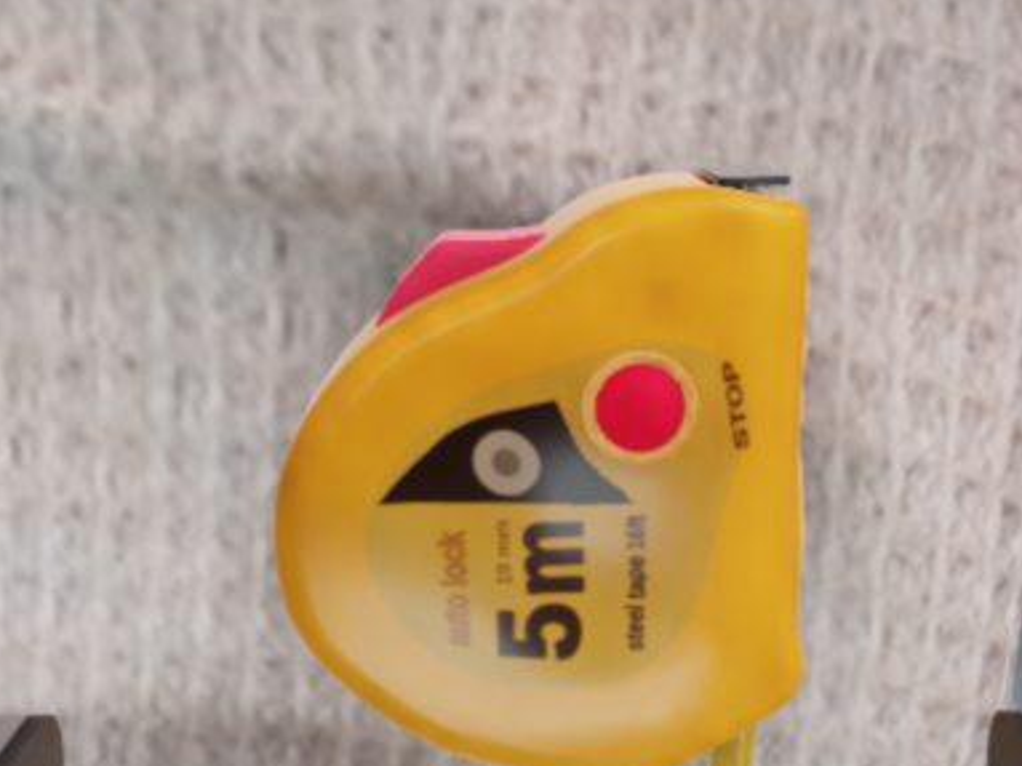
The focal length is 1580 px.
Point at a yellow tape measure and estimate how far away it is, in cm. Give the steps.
Pixel: (572, 455)
Edge pixels: (288, 615), (797, 625)
Span in pixels = √((797 - 288)² + (625 - 615)²) = 509 px
Physical span ≈ 6.2 cm
Distance = focal length · physical span / span in pixels = 1580 · 6.2 / 509 = 19.2 cm
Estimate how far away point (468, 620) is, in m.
0.19
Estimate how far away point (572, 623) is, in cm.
19.3
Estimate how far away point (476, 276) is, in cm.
19.1
